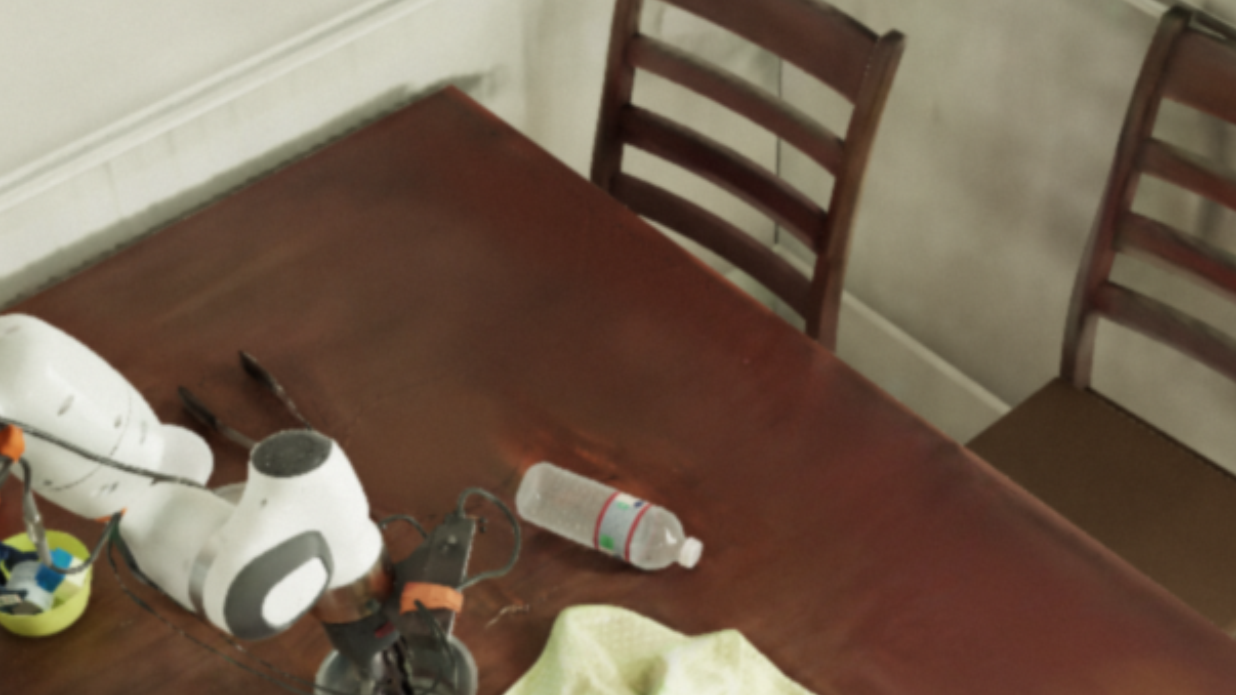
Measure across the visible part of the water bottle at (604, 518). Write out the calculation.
Physical size ≈ 17.9 cm
Edge pixels: (520, 485), (681, 549)
Size in the image = sqrt((681 - 520)^2 + (549 - 485)^2) = 173 px
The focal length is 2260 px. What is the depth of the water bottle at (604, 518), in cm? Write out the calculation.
Distance from the camera = focal length * physical size / size in the image = 2260 * 17.9 / 173 = 233.8 cm
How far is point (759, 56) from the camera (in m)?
3.254
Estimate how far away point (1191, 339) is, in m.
2.687
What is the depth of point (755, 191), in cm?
280.3
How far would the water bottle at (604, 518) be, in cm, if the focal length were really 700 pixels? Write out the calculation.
Distance from the camera = focal length * physical size / size in the image = 700 * 17.9 / 173 = 72.4 cm
